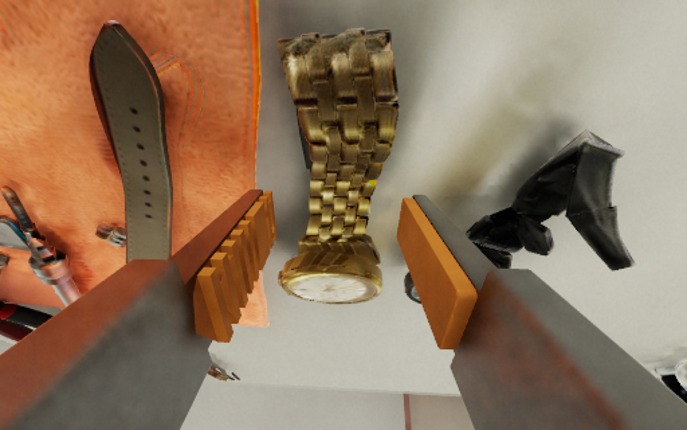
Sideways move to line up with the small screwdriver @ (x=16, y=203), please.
126 millimeters left.
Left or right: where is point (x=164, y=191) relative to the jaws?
Left.
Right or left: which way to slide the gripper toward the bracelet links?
Left.
